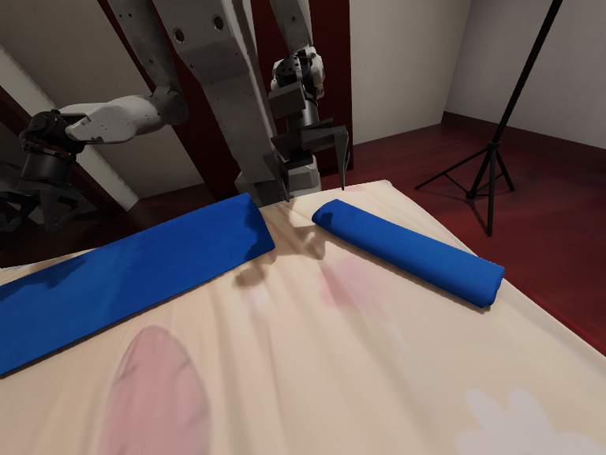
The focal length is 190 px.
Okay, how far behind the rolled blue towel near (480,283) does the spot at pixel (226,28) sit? 28.3 cm.
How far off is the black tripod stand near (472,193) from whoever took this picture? 105.4 cm.
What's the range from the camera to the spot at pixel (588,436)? 15.3 cm.
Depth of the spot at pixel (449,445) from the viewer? 16.4 cm.
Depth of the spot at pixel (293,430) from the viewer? 19.2 cm.
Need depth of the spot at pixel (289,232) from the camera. 41.5 cm.
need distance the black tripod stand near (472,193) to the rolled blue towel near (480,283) 111.9 cm.
